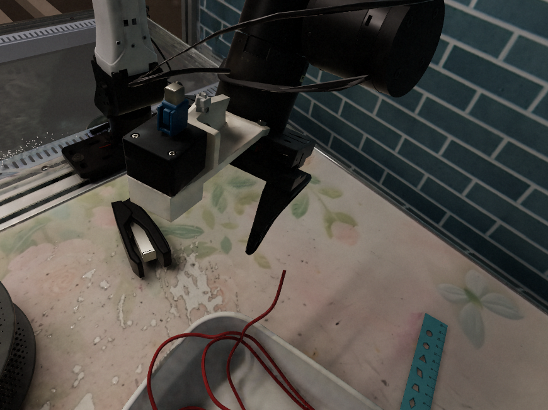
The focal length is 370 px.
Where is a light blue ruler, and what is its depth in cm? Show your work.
Location: (421, 404)
Edges: (412, 361), (438, 368)
Span in the image = √((438 − 412)² + (368 − 361)²) = 27 px
Actual span ≈ 3.1 cm
Distance from the camera = focal length × actual span / span in the image = 370 × 3.1 / 27 = 42.5 cm
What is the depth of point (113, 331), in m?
0.398
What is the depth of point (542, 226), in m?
0.512
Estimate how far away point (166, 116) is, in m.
0.173
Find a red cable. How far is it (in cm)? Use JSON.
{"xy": [148, 381], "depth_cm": 31.0}
